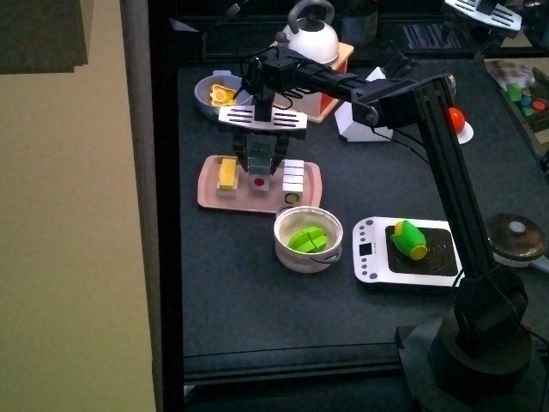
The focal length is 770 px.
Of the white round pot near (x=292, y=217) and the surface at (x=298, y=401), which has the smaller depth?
The surface at (x=298, y=401)

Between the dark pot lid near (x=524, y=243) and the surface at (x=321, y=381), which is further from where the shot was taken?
The dark pot lid near (x=524, y=243)

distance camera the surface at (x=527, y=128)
About 1.82 m

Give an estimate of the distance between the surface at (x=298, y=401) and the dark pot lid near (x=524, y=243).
About 0.49 m

